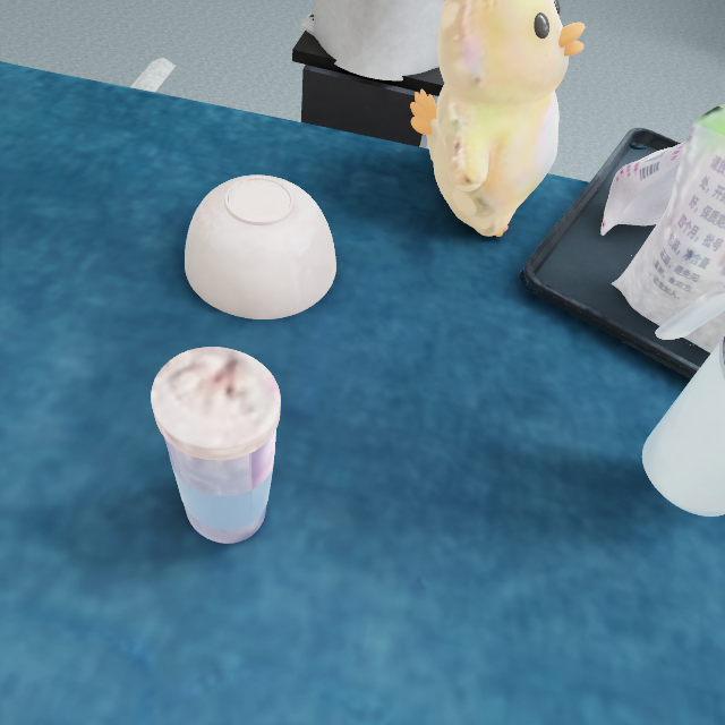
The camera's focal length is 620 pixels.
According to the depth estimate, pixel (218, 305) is 444 millimeters from the camera.
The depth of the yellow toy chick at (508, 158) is 468 millimeters.
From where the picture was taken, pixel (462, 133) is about 456 millimeters away.
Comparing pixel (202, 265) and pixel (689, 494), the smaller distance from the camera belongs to pixel (689, 494).
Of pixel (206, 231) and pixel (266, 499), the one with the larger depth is pixel (206, 231).
